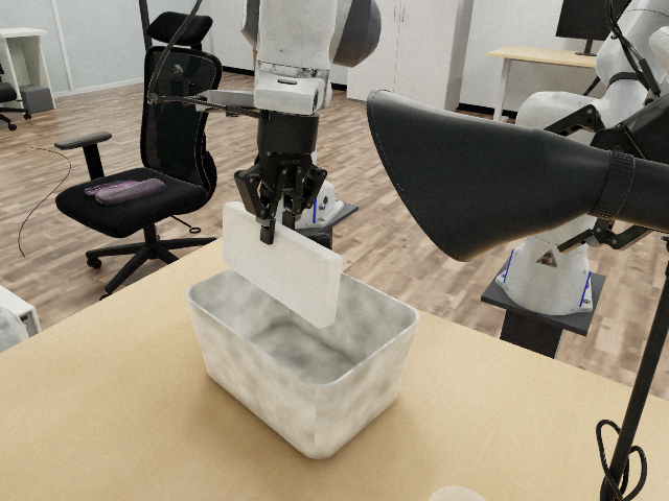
- How far off is the black desk lamp seen at 459,181 from whoever took this picture, in mm? Digits only.
= 339
- If I'm looking through this camera, how far away is the purple package seen at 112,195, in mm? Digits only.
= 2170
- What distance is there between the black desk lamp seen at 459,181 and the office chair seen at 183,173, in mm? Digits only.
= 2315
- How far away does the point at 325,38 sit from the point where this was shot, in mm? Digits only.
= 577
